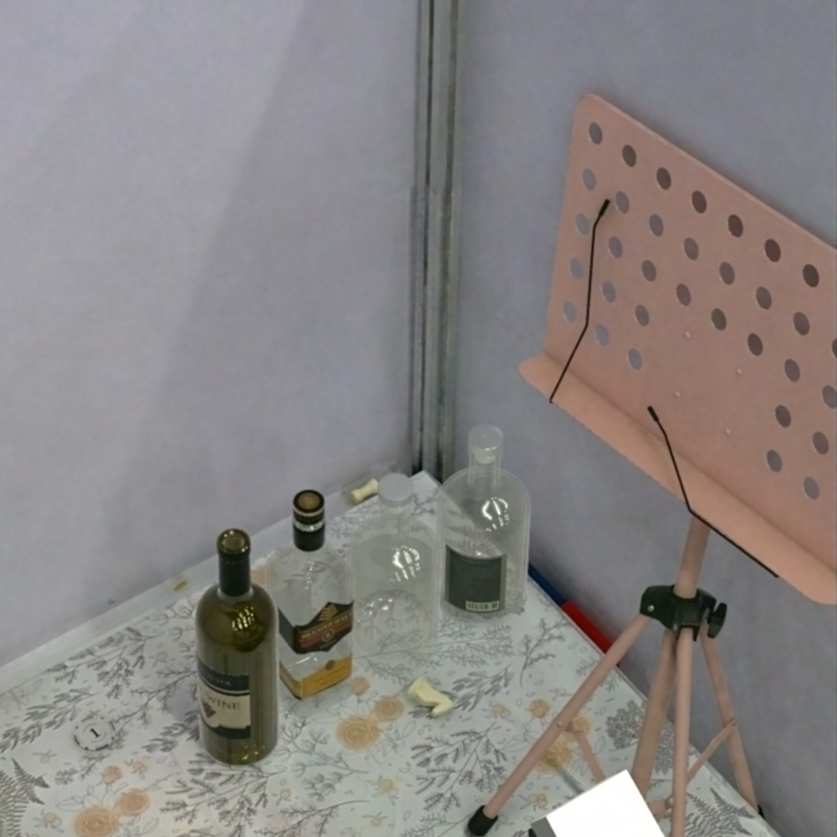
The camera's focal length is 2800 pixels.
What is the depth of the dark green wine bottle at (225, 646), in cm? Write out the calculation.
Physical span ≈ 7.5 cm
Endpoints: (195, 647), (278, 646)
Span in pixels = sqrt((278 - 195)^2 + (647 - 646)^2) = 83 px
Depth = focal length * physical span / span in pixels = 2800 * 7.5 / 83 = 253.0 cm
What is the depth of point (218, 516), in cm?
276.3
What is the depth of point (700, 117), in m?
2.19
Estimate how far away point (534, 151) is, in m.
2.45
